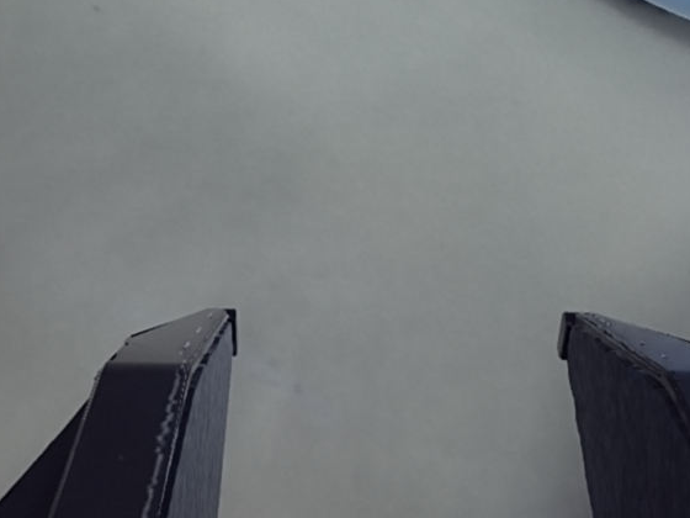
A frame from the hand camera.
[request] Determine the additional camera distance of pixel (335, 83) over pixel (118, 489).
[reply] 124 millimetres.
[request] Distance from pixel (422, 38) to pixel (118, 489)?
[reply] 152 millimetres.
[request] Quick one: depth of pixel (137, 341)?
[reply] 88 millimetres.
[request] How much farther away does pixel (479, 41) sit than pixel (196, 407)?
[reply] 128 millimetres.
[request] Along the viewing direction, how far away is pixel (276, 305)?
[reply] 169 millimetres.
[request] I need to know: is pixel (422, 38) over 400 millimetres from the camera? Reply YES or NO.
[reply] NO.
